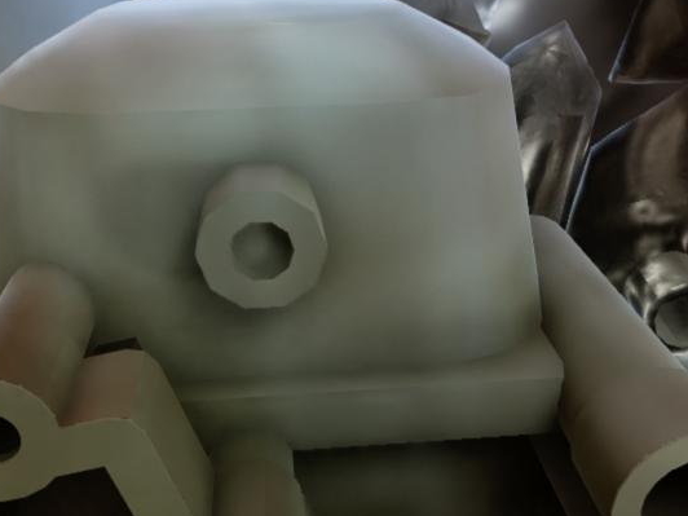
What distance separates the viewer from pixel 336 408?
0.242 ft

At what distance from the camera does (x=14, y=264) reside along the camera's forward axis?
73mm

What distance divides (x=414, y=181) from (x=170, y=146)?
20 mm

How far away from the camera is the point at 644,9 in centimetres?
25.8

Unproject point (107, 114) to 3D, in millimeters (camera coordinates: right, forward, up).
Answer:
(-19, 68, 11)

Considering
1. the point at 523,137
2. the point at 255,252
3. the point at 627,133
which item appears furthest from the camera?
the point at 627,133

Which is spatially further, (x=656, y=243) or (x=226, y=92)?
(x=656, y=243)

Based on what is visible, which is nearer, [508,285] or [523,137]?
[508,285]

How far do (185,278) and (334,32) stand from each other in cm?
2.4

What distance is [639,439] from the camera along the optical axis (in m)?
0.06

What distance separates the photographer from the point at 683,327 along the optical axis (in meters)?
0.28

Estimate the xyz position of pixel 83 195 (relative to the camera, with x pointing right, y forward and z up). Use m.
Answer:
(-0.021, 0.070, 0.005)

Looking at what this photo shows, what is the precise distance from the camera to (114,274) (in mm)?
71

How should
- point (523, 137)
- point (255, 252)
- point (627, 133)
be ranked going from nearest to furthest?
point (255, 252)
point (523, 137)
point (627, 133)

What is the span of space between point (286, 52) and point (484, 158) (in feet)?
0.06

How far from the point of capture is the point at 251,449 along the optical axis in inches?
2.80

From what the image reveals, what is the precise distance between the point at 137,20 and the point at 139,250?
22 mm

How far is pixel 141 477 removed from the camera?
0.06 metres

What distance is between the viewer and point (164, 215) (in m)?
0.07

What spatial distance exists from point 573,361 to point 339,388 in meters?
0.02

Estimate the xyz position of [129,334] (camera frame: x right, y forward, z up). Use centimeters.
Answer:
(-1.8, 7.3, -0.6)

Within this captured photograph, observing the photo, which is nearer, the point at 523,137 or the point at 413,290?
the point at 413,290
